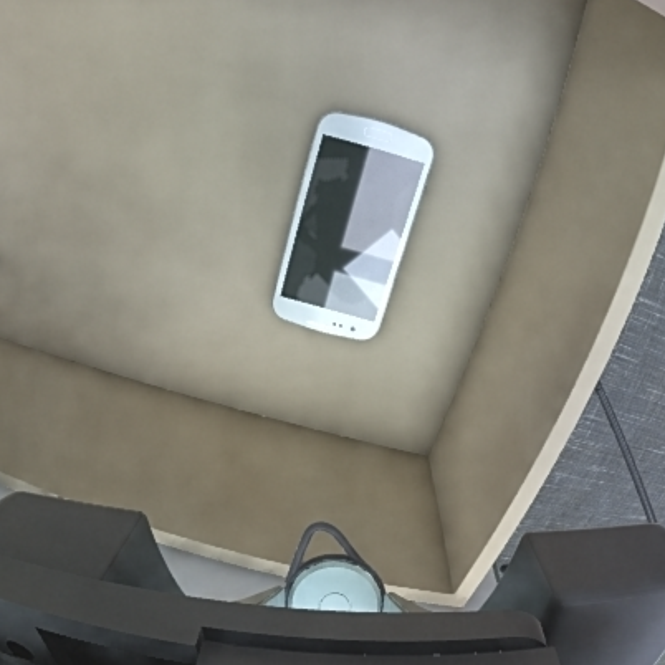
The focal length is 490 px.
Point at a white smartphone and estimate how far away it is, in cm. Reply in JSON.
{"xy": [328, 237], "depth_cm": 27.5}
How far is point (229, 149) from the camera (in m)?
0.265
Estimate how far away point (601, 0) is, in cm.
19.7
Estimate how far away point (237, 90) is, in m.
0.250
